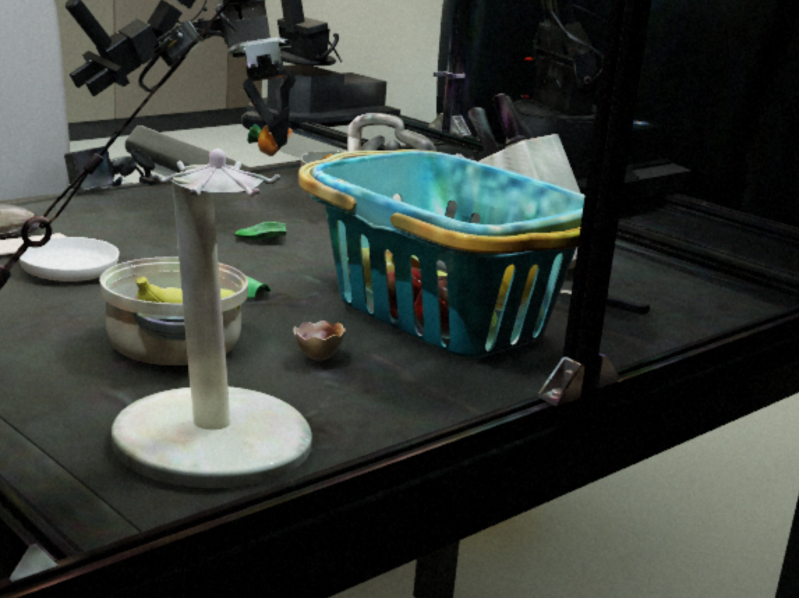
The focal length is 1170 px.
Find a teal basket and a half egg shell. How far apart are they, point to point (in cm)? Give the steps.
Teal basket: at (346, 184), depth ≈ 101.6 cm
Half egg shell: at (315, 338), depth ≈ 95.3 cm
Gap across the image ≈ 13.5 cm
Depth gap = 101.6 - 95.3 = 6.3 cm
Distance = √(gap across the image² + depth gap²) = √(13.5² + 6.3²) = 14.9 cm
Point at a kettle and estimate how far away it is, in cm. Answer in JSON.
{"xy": [414, 138], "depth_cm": 131.7}
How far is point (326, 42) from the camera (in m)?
1.791
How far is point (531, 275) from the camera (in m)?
1.032
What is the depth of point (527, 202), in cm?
108.0
